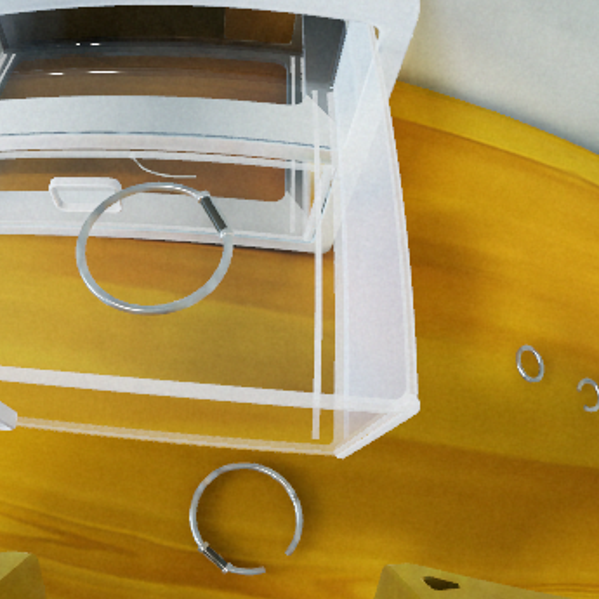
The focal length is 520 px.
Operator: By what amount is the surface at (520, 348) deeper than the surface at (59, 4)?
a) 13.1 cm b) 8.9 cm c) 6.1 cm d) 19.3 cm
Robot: a) 13.1 cm
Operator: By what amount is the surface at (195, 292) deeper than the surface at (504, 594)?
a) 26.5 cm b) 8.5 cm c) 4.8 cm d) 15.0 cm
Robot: b) 8.5 cm
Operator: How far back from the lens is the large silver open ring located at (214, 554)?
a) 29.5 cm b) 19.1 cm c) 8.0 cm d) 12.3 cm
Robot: b) 19.1 cm
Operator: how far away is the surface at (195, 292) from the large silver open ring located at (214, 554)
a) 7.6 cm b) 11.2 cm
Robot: b) 11.2 cm
